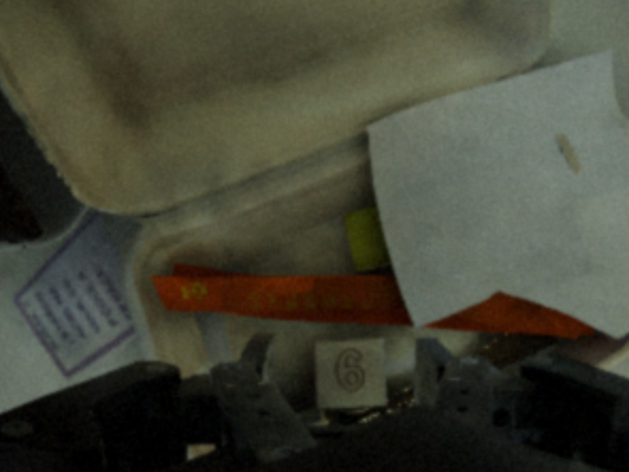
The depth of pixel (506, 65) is 227 millimetres.
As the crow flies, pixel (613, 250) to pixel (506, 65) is 109 millimetres.
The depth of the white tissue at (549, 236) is 214 millimetres.
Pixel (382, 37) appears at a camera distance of 236 millimetres.
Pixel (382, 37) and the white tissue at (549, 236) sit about 130 millimetres from each other.
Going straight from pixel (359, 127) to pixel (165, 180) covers 96 millimetres.
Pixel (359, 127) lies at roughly 225 millimetres from the camera.
